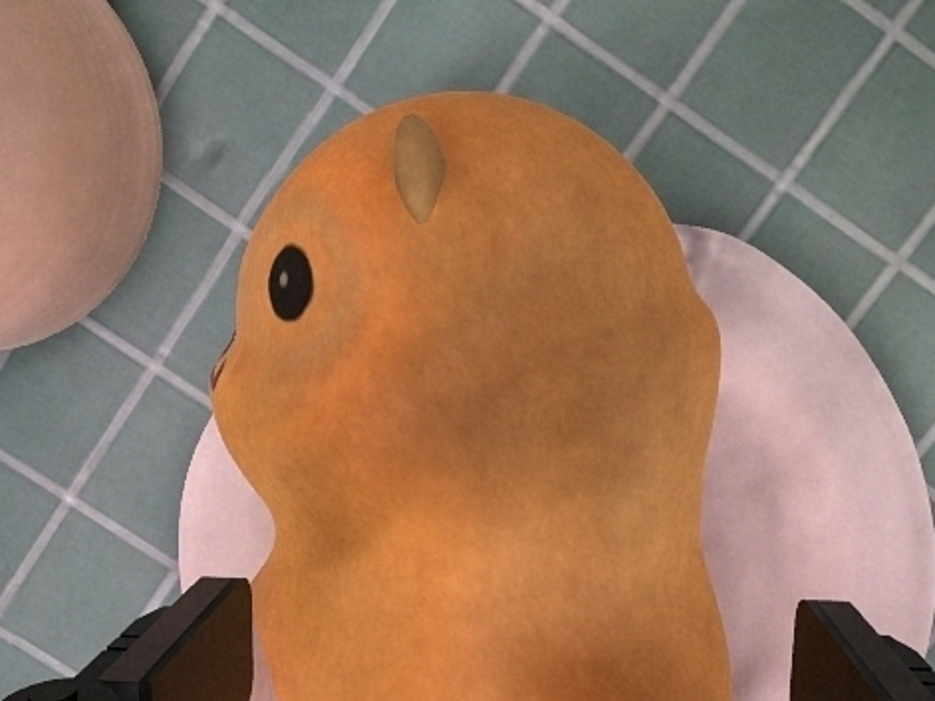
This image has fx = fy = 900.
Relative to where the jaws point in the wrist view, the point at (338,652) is 1.0 centimetres down.
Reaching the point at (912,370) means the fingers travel 10.8 centimetres right, 2.8 centimetres up and 11.6 centimetres forward.
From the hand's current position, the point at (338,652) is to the left.
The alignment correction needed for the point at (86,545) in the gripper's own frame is 13.1 centimetres left and 2.6 centimetres down.
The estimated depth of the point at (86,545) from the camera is 26.7 centimetres.
